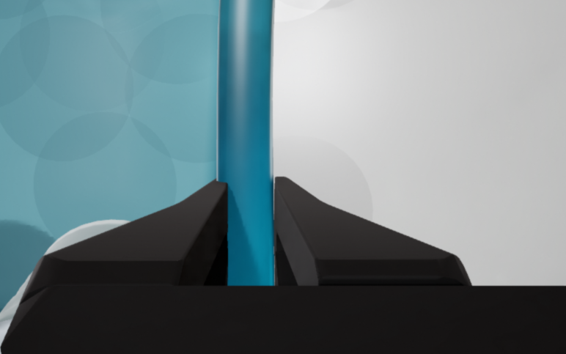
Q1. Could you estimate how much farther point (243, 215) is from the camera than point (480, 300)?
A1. ~0.069 metres.

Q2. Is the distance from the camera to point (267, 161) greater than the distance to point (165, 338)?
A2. Yes.

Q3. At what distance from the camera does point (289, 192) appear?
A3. ~0.143 metres.

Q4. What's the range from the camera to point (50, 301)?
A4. ~0.085 metres.

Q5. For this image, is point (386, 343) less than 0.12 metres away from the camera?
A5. Yes.

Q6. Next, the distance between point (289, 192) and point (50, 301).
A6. ~0.066 metres.

